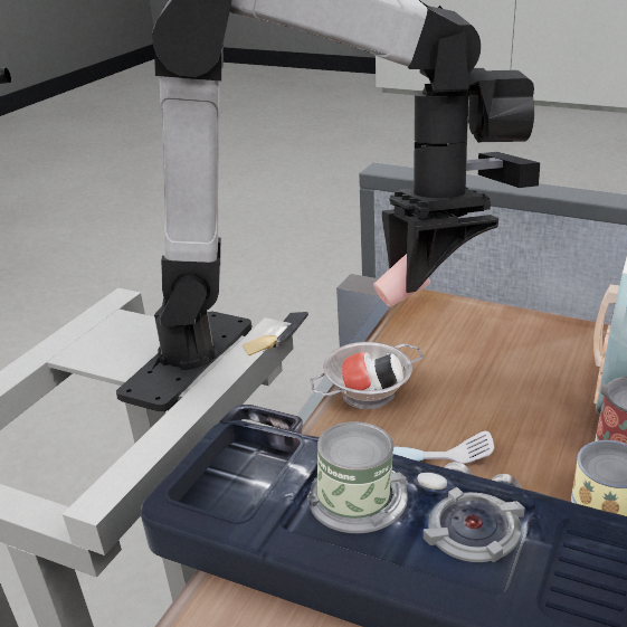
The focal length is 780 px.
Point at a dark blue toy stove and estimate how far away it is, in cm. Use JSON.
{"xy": [402, 580], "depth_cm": 60.1}
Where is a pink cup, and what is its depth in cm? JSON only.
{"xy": [389, 288], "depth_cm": 85.9}
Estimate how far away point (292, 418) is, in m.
0.778
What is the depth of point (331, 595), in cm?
61.3
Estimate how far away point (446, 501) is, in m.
0.666
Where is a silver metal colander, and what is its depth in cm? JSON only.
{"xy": [329, 370], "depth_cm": 86.7}
